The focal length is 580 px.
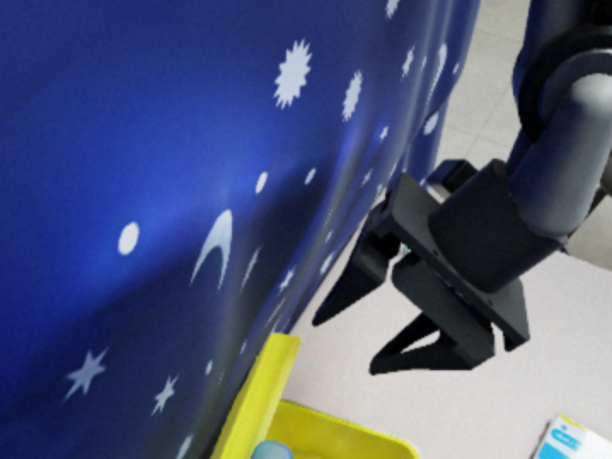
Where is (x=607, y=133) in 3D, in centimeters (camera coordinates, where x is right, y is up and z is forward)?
(12.3, 3.9, 24.2)

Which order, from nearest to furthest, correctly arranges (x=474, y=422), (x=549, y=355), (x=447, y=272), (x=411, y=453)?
(x=447, y=272)
(x=411, y=453)
(x=474, y=422)
(x=549, y=355)

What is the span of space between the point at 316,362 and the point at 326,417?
172 mm

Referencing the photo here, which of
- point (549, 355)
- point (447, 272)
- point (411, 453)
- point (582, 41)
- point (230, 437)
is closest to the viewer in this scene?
point (582, 41)

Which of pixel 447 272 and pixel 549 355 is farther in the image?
pixel 549 355

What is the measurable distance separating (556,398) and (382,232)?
1.604 feet

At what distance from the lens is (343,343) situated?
2.360 feet

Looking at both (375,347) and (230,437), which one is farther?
(375,347)

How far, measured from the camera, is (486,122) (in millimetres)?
2077

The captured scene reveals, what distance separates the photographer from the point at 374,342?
0.720 meters

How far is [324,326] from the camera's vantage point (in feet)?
2.413

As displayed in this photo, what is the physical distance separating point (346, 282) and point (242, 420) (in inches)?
4.96

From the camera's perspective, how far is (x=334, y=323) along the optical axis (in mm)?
738

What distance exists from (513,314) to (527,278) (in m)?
0.494

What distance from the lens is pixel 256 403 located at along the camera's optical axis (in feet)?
1.243

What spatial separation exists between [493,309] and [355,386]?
1.350ft

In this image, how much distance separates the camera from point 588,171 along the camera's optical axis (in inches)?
9.99

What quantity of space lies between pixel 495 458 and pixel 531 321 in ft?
0.613

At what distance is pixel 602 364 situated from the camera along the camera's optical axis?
2.273 feet

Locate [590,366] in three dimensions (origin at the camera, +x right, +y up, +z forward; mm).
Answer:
(340, -163, 692)

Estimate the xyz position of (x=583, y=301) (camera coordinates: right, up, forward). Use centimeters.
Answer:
(35.7, -9.3, 74.9)

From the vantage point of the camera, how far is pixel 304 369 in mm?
699

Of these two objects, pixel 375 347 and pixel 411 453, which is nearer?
pixel 411 453
